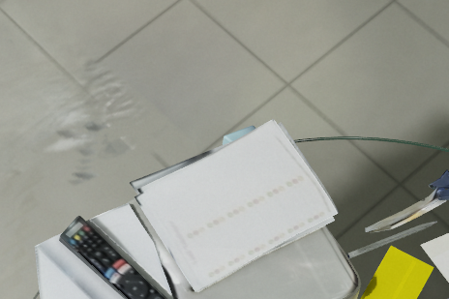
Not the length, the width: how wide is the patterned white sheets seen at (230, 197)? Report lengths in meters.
0.15

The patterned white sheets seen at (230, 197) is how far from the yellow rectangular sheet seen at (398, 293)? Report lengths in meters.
0.24

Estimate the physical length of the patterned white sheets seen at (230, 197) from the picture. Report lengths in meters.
0.22

